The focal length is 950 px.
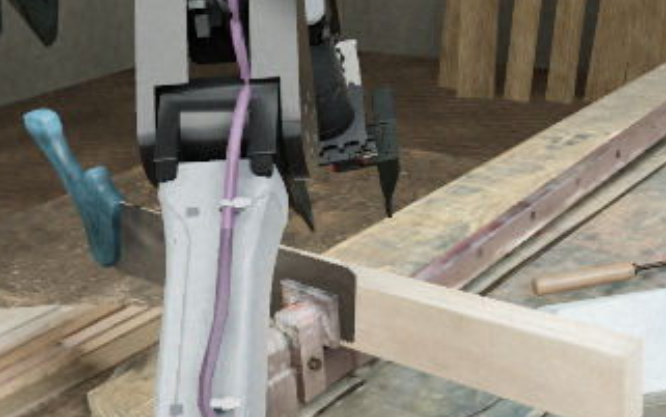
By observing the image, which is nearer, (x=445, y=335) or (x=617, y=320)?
(x=445, y=335)

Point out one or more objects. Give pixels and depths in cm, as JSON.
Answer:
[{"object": "blue handled handsaw", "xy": [96, 200], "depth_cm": 92.6}, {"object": "long light brown wooden plank", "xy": [598, 362], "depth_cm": 61.5}]

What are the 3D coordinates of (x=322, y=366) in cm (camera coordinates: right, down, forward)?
(-0.8, 13.0, 78.5)

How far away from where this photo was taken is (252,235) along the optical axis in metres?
0.487

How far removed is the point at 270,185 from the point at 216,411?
0.403ft

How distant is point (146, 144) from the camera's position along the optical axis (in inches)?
20.51

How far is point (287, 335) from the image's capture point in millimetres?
761

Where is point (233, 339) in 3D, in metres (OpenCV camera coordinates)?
(-0.048, 0.063, 0.461)

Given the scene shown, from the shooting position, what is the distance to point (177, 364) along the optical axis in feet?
1.508

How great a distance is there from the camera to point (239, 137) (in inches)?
19.54

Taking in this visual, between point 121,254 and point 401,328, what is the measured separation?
34.6 cm

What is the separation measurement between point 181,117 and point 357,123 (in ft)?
1.187

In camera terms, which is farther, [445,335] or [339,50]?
[339,50]

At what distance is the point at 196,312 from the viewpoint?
46.8 centimetres

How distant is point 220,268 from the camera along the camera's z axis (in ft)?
1.543

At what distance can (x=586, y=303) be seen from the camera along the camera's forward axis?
35.99 inches

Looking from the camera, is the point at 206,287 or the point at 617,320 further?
the point at 617,320

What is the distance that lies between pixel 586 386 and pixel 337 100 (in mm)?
339
